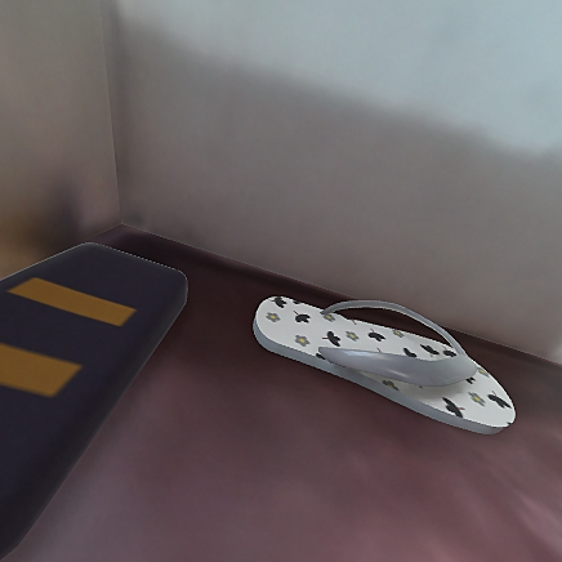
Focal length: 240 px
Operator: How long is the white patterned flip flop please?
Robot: around 0.241 metres
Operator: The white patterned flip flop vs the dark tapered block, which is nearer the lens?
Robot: the dark tapered block
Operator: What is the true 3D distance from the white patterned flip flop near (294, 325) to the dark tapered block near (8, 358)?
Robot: around 0.175 metres
